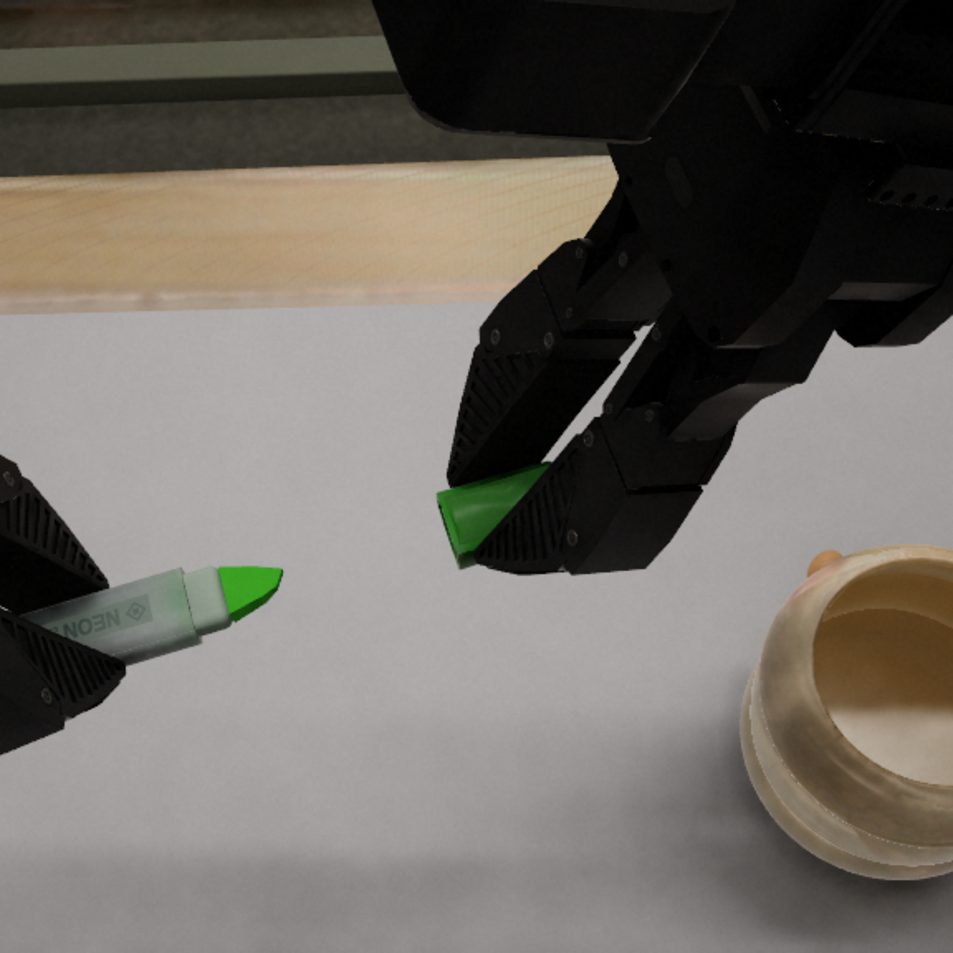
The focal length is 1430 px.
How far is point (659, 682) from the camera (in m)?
0.58
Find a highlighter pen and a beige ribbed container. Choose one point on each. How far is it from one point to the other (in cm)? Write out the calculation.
Highlighter pen: at (171, 624), depth ≈ 42.6 cm
Beige ribbed container: at (932, 717), depth ≈ 56.3 cm
Offset in the image plane ≈ 28.3 cm
Depth offset = 56.3 - 42.6 = 13.7 cm
Distance = √(offset in the image plane² + depth offset²) = √(28.3² + 13.7²) = 31.4 cm
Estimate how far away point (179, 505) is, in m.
0.64
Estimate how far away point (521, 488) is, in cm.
43.1
